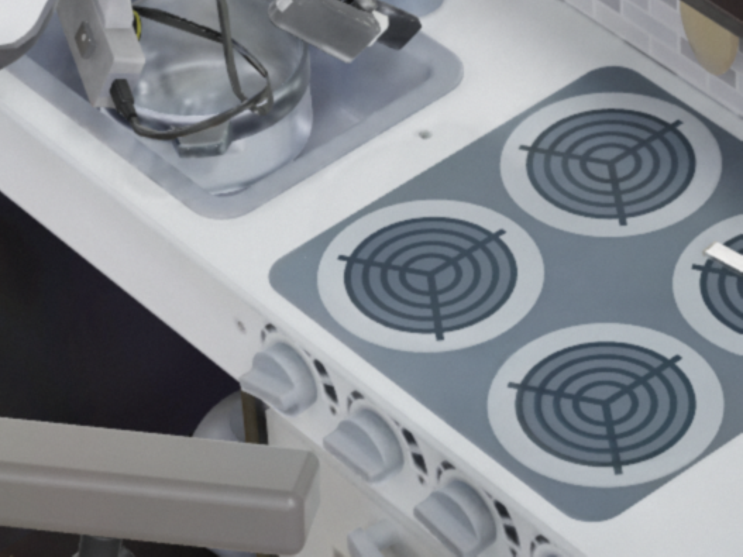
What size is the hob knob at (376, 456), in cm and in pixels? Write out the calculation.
Real span ≈ 4.0 cm
Edges: (341, 421), (396, 476)
Span in pixels = √((396 - 341)² + (476 - 421)²) = 78 px
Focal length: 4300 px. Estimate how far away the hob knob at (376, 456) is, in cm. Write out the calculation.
Distance = focal length × real span / span in pixels = 4300 × 4.0 / 78 = 220.5 cm
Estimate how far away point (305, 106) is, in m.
2.417
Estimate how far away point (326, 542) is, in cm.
234.6
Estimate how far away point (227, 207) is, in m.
2.286
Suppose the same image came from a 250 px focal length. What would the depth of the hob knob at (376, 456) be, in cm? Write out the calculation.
Distance = focal length × real span / span in pixels = 250 × 4.0 / 78 = 12.8 cm
